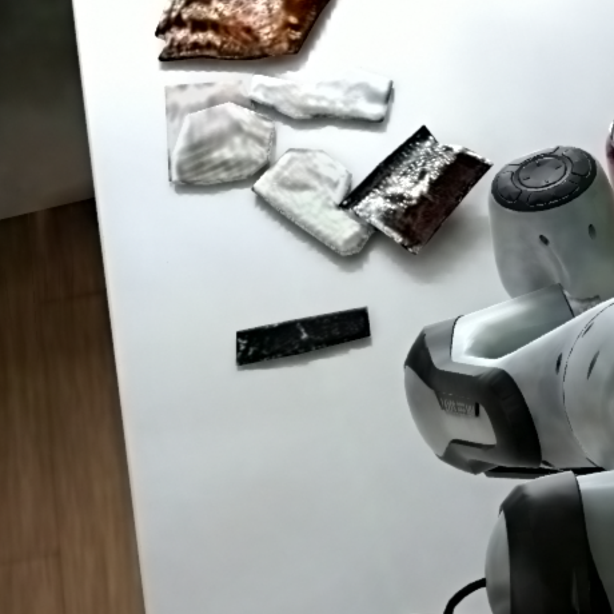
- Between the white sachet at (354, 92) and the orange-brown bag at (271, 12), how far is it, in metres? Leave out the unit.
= 0.12
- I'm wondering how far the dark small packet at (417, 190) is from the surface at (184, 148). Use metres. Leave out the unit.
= 0.23
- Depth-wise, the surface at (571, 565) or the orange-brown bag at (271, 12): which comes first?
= surface at (571, 565)
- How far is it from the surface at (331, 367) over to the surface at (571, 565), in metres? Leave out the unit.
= 0.95
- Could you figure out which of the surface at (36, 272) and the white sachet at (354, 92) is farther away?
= surface at (36, 272)
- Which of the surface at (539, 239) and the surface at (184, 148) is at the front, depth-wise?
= surface at (539, 239)
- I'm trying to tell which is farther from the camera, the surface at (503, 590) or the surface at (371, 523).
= surface at (371, 523)
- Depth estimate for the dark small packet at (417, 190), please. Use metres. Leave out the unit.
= 2.64
